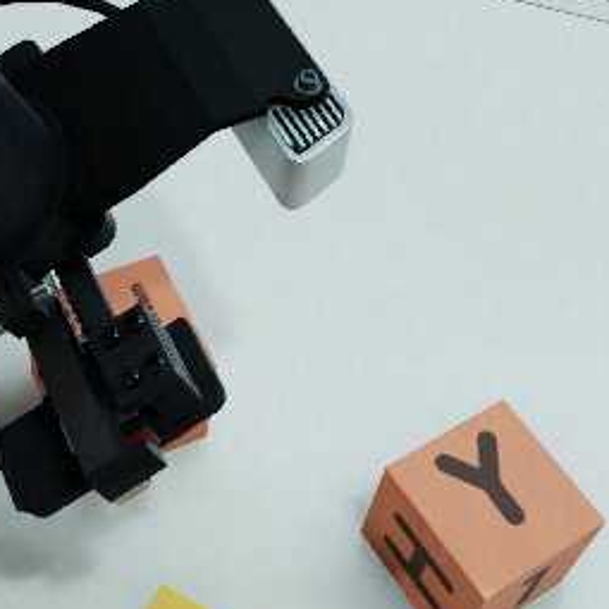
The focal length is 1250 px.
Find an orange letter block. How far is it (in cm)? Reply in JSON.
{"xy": [450, 533], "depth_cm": 38.0}
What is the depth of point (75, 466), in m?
0.318
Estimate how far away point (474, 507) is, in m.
0.385
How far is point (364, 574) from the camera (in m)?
0.421
